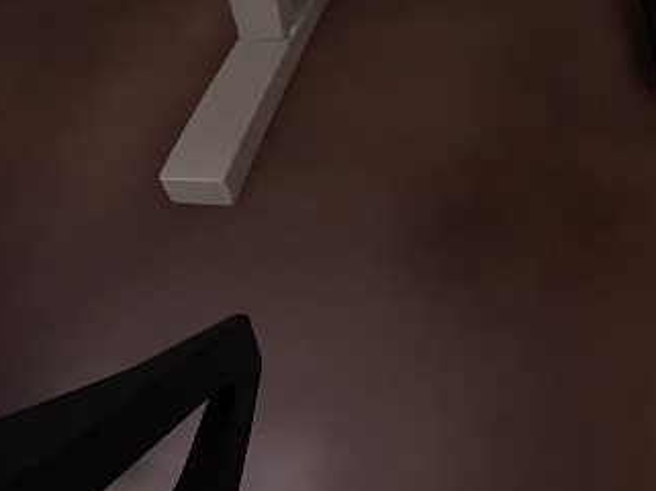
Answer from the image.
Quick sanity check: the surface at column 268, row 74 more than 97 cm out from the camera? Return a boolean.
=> False
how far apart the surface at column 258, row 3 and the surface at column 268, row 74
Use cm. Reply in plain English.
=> It comes to 7.1 cm.
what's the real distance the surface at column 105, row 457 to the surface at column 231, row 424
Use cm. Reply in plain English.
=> I get 3.9 cm.
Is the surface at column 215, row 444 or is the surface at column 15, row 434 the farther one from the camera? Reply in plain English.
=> the surface at column 215, row 444
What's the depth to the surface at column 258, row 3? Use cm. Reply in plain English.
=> 49.3 cm or so.
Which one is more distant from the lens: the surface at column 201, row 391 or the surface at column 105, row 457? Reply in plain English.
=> Farther: the surface at column 201, row 391
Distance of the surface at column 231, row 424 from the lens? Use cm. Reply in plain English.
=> Close to 10.8 cm.
